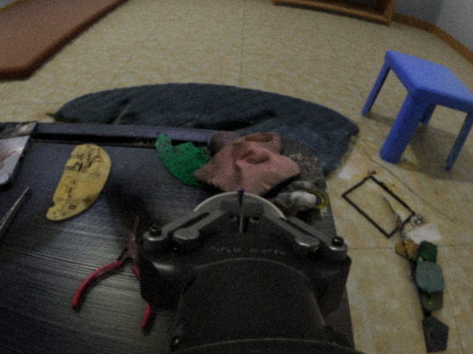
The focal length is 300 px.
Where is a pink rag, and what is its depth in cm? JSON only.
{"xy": [241, 166], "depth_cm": 32.7}
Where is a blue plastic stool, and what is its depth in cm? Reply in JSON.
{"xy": [428, 78], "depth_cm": 71.5}
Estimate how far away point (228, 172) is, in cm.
34.3
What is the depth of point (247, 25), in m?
1.641
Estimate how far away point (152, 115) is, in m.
0.836
